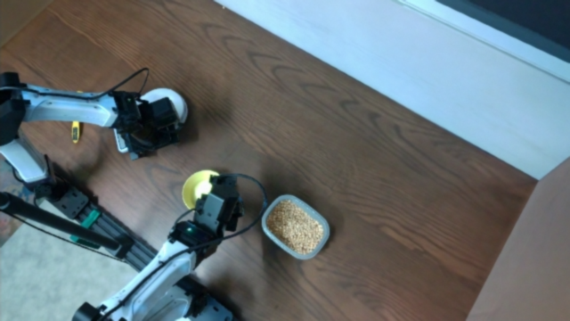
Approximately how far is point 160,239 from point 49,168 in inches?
12.74

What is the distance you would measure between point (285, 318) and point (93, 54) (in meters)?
1.011

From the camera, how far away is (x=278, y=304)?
101.6 cm

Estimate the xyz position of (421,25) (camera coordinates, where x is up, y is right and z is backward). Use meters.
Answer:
(0.297, 0.301, -0.898)

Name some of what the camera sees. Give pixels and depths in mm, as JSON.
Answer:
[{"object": "beige grains", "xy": [303, 214], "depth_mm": 1049}]

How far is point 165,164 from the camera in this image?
1170 mm

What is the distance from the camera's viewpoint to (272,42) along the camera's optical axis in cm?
130.2

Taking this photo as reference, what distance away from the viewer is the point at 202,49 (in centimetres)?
130.7

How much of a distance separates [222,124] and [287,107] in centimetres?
19.9

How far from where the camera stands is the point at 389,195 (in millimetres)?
1100

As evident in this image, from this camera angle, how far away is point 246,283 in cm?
103.9

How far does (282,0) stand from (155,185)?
0.629 meters

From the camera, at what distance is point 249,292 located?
40.58 inches

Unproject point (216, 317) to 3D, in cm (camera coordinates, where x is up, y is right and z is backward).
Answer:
(-37.7, -16.3, -97.9)

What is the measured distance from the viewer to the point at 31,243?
1.872m

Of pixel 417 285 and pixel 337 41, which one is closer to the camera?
pixel 417 285

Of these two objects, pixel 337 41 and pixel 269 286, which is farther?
pixel 337 41

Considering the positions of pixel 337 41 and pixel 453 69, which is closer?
pixel 453 69
